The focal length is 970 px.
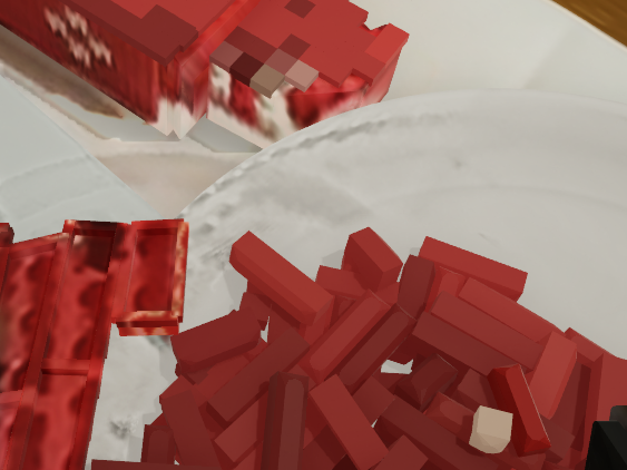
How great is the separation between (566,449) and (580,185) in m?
0.063

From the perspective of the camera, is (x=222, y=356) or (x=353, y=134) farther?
(x=353, y=134)

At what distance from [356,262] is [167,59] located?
54 millimetres

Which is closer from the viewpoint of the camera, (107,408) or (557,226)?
(107,408)

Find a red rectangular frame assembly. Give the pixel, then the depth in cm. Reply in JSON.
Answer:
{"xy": [254, 43], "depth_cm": 19.8}

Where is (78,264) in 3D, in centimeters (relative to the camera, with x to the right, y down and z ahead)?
(-2.7, 0.3, 11.1)

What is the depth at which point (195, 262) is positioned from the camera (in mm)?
182

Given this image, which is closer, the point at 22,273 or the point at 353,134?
the point at 22,273

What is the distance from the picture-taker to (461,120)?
0.204m

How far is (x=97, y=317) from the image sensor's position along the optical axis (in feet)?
0.351

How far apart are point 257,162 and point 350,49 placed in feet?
0.106

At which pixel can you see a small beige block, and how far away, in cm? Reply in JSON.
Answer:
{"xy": [496, 421], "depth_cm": 16.8}

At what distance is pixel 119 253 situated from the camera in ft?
0.362

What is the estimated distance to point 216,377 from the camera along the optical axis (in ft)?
0.576

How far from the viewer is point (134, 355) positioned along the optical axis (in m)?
0.171

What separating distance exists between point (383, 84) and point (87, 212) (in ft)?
0.230

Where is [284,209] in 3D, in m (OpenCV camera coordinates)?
(-0.006, -0.005, 0.194)

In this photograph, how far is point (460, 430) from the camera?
17.1cm

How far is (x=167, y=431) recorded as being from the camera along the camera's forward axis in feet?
0.537
